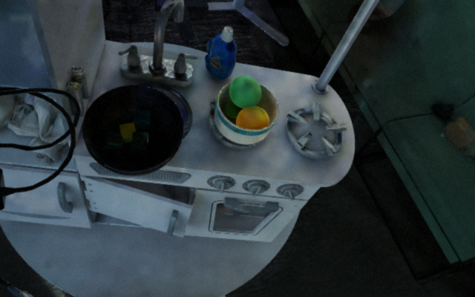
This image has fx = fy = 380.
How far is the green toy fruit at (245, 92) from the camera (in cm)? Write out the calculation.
Actual size ≈ 6.0 cm
Opposite edges: (245, 75), (245, 107)
Size in the image = 107 - 75 = 32 px
Distance from the camera = focal length · actual size / size in the image = 380 · 6.0 / 32 = 71.2 cm
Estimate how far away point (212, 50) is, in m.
0.81
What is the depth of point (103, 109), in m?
0.69
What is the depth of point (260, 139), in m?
0.74
